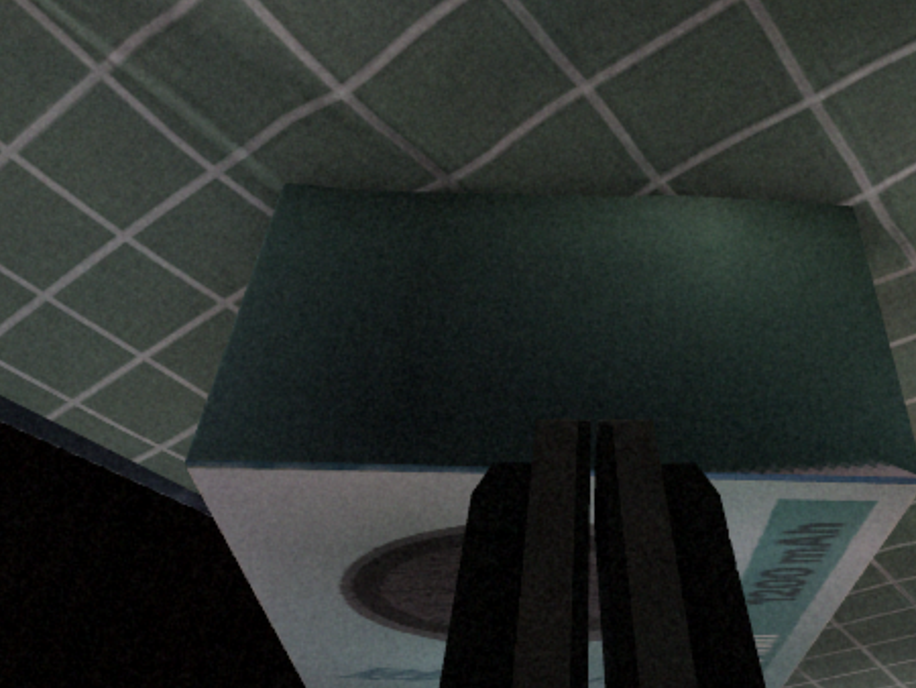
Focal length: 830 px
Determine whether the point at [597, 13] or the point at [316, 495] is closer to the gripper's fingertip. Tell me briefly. That's the point at [316, 495].
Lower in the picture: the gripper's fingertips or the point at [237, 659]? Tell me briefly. In the picture, the point at [237, 659] appears lower than the gripper's fingertips.
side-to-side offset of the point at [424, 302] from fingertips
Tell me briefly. About 40 mm to the left.
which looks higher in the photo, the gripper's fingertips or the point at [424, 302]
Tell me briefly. The point at [424, 302] is higher in the photo.
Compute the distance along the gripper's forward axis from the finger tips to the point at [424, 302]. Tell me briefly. 107 mm from the fingertips.
